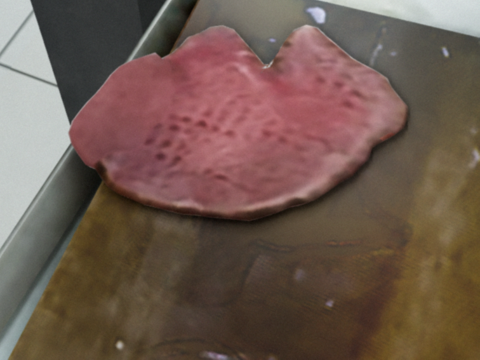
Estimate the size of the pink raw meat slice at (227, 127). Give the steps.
Actual size ≈ 15.9 cm
Endpoints: (102, 180), (371, 67)
Apparent size = √((371 − 102)² + (180 − 67)²) = 292 px
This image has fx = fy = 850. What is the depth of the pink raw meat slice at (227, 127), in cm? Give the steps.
Distance = focal length × actual size / apparent size = 850 × 15.9 / 292 = 46.3 cm
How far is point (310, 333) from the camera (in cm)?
39.5
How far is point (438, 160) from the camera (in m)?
0.437
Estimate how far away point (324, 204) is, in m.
0.430
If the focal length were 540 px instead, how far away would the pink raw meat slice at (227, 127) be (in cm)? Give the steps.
Distance = focal length × actual size / apparent size = 540 × 15.9 / 292 = 29.4 cm
